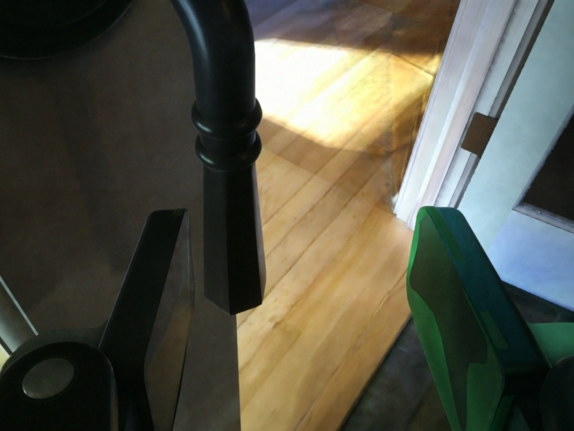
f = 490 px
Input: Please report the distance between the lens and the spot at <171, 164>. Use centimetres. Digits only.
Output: 18.8
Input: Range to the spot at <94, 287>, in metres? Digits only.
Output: 0.185
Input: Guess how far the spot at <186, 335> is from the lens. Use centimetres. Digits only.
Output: 8.5
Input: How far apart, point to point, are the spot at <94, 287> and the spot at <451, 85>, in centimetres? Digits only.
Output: 92.0
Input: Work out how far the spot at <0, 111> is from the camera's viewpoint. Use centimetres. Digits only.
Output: 12.0
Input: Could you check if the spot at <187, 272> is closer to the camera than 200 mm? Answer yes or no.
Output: yes
